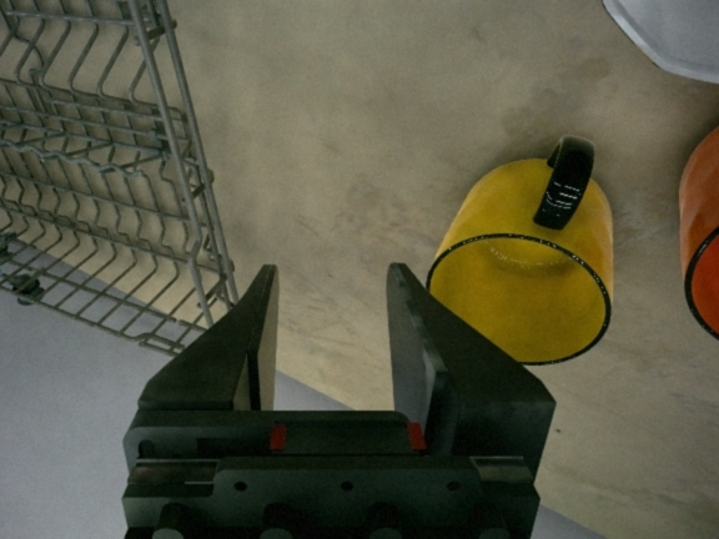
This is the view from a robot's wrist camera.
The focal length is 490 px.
Quick sanity check: pixel (532, 67) more than 0.49 meters out from the camera?
[A] Yes
[B] No
-> [B] No
Estimate the true distance between the yellow cup at (548, 231) and the grey dish rack at (24, 295).
[A] 0.297 meters
[B] 0.505 meters
-> [B] 0.505 meters
Depth estimate for the grey dish rack at (24, 295), please.
[A] 0.484 meters
[B] 0.272 meters
-> [A] 0.484 meters
From this vantage point, how far off is the yellow cup at (548, 231)?
[A] 0.232 meters
[B] 0.142 meters
-> [A] 0.232 meters
Which one's nearer, pixel (26, 26) or pixel (664, 63)?
[A] pixel (664, 63)
[B] pixel (26, 26)
-> [A] pixel (664, 63)
Measure the straight-line distance from pixel (26, 26) to pixel (532, 67).
[A] 0.089 meters
[B] 0.389 meters
[C] 0.186 meters
-> [B] 0.389 meters
Quick one: pixel (524, 498) nearer the lens than pixel (264, 196)?
[A] No
[B] Yes
-> [B] Yes
